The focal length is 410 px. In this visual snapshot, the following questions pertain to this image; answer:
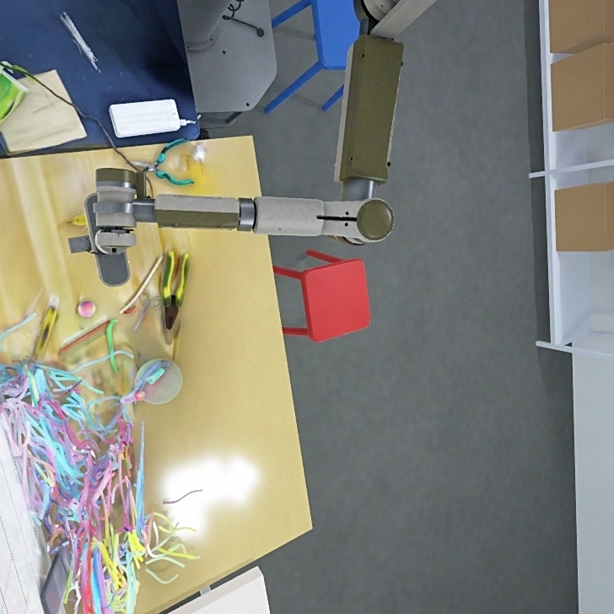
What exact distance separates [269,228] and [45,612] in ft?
2.96

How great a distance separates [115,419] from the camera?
96.5 centimetres

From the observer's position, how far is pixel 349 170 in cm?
64.4

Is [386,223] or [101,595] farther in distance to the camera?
[101,595]

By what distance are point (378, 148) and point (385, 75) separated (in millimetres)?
107

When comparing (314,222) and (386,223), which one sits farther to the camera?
(386,223)

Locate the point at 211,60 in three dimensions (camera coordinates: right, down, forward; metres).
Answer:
(-0.325, -0.840, 1.338)

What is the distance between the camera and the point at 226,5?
111.3cm

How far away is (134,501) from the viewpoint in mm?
996

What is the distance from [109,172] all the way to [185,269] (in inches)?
20.55

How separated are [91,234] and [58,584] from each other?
0.79m

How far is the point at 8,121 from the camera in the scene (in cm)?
78.3

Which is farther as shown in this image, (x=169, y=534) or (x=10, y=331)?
(x=169, y=534)

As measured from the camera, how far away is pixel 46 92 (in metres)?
0.81

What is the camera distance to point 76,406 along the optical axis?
90.6cm

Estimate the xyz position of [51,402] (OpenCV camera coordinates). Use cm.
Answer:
(-57.6, 21.6, 87.7)

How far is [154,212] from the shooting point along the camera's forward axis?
1.679 ft
